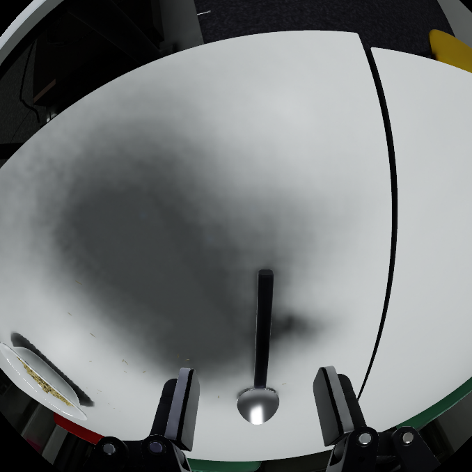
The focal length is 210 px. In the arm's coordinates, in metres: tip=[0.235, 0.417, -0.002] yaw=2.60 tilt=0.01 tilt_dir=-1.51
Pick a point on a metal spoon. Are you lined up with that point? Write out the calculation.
Metal spoon: pixel (255, 402)
Going straight down, the gripper lands at: (255, 313)
Offset right in the picture ≈ 0.005 m
Offset up in the picture ≈ -0.130 m
Picture right, in the arm's axes = (cos(yaw), sin(yaw)) = (cos(2.60), sin(2.60)) = (-0.857, 0.516)
Picture up, in the arm's axes = (-sin(yaw), cos(yaw)) = (-0.516, -0.857)
Move = offset right × picture right + offset up × picture up = 0.005 × (-0.857, 0.516) + (-0.130) × (-0.516, -0.857) = (0.063, 0.114) m
New position = tip + move = (0.235, 0.417) + (0.063, 0.114) = (0.298, 0.531) m
Length of the move = √(0.063² + 0.114²) = 0.130 m
Lined up (within 0.02 m)? 0.130 ≥ 0.02, so no
